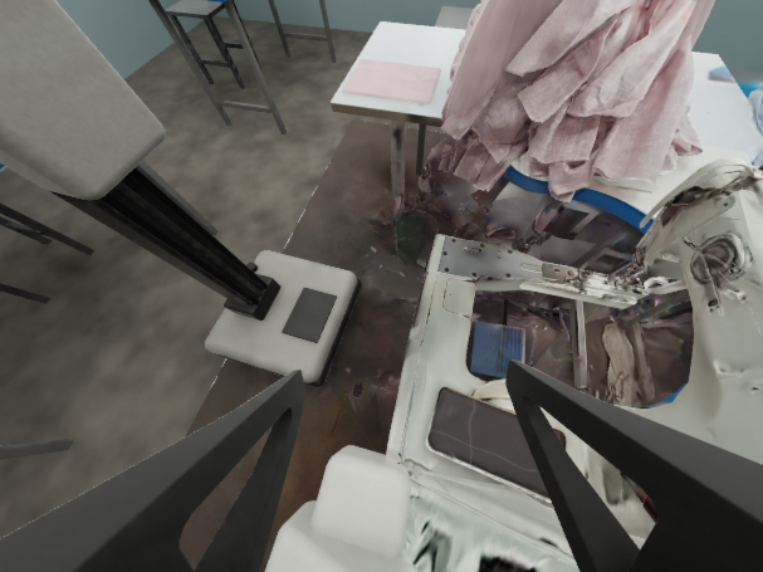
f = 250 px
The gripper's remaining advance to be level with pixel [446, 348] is 24 cm.
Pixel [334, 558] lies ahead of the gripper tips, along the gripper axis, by 4 cm.
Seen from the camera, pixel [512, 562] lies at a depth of 20 cm.
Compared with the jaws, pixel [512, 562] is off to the right.
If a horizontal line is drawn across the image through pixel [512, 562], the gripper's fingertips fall above it.
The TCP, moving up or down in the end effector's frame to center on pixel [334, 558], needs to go 24 cm down.
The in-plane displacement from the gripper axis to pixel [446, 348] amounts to 8 cm to the right and 17 cm down.
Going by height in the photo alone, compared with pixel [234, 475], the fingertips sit higher.
